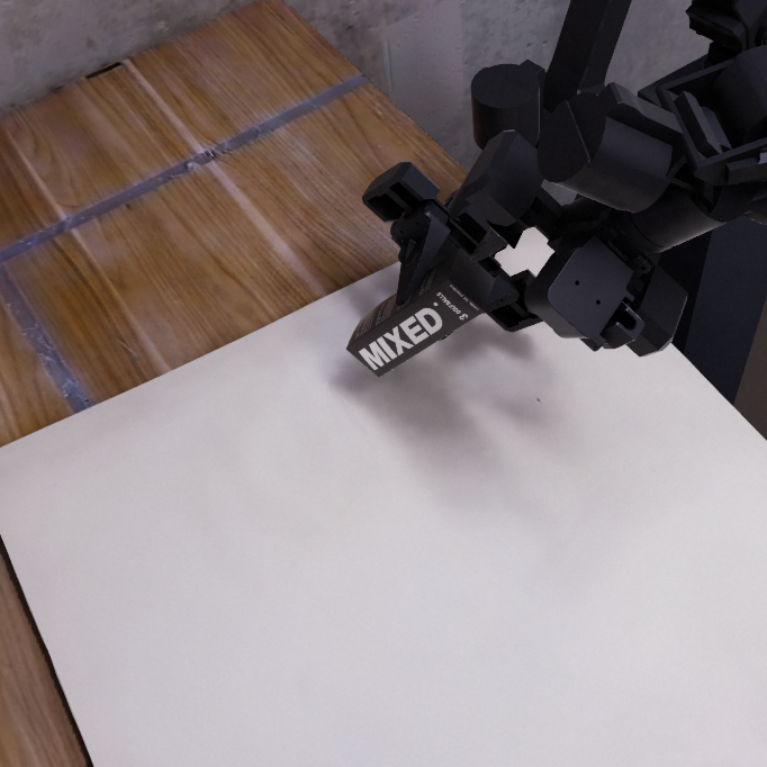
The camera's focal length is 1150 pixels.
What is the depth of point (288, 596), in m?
0.934
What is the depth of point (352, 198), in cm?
123.1
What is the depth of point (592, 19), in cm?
97.5
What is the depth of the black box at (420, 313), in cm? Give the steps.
Actual span ≈ 4.5 cm
Opposite edges: (409, 297), (439, 340)
Span in pixels = √((439 - 409)² + (340 - 297)²) = 52 px
Depth = focal length · actual span / span in pixels = 1150 · 4.5 / 52 = 99.5 cm
